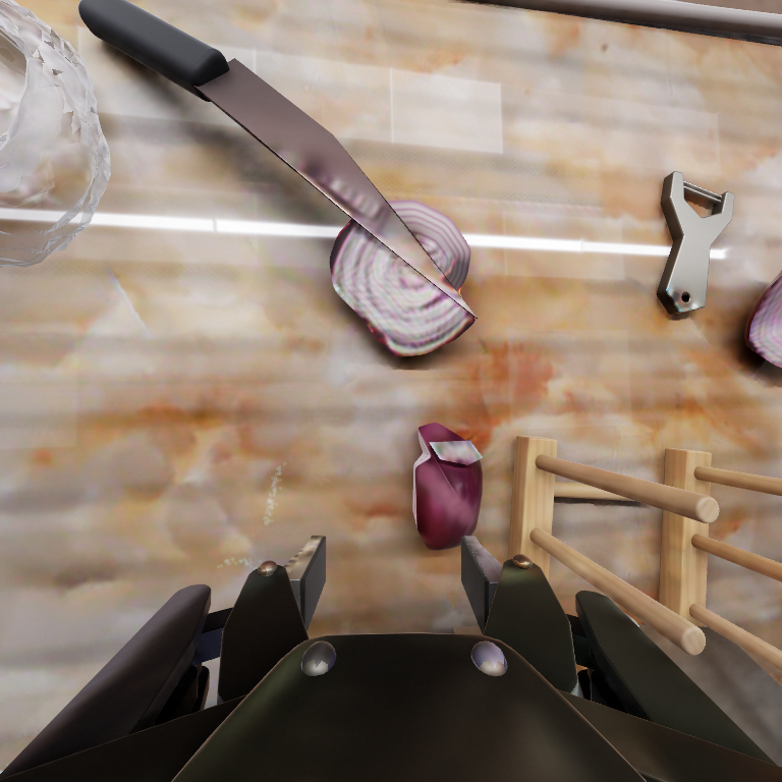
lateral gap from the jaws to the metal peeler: right 212 millimetres
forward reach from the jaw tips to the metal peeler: 73 millimetres
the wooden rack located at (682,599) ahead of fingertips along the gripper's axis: 60 millimetres
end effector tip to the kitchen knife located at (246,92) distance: 236 millimetres
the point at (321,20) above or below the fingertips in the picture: above
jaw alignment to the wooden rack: right 184 millimetres, down 56 millimetres
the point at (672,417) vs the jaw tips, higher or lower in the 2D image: higher
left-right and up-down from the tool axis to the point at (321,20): left 45 millimetres, up 306 millimetres
